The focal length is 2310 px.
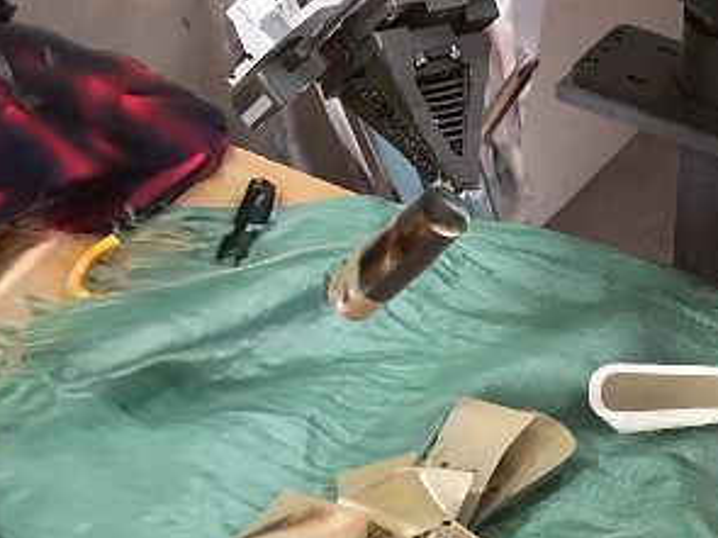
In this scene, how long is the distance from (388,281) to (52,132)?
363 mm

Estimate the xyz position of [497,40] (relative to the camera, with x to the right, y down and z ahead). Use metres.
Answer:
(0.118, -0.194, 1.965)

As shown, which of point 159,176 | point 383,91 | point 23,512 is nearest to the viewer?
point 383,91

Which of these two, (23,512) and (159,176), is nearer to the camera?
(23,512)

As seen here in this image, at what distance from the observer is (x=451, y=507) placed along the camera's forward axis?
3.894ft

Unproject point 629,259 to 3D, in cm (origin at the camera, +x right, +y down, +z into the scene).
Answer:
(16.3, -0.6, 139.9)

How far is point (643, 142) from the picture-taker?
8.876 feet

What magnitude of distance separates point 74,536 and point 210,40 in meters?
0.75

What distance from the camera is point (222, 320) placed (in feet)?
4.41

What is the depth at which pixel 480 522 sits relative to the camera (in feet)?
4.07

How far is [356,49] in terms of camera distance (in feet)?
3.92

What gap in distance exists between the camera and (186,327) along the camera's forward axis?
1.34 metres

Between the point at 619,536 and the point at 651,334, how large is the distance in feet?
0.55

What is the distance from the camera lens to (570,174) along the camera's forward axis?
260.5 cm

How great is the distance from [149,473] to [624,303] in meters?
0.30

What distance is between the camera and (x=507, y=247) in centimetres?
139.3

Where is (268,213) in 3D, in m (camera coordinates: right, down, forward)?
(-0.056, -0.035, 1.441)

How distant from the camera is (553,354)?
132.7 centimetres

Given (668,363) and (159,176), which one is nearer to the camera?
(668,363)

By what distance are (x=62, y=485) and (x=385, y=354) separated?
20.8 cm

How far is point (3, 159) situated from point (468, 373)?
0.32 meters

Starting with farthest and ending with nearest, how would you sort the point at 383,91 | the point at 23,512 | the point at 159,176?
the point at 159,176, the point at 23,512, the point at 383,91
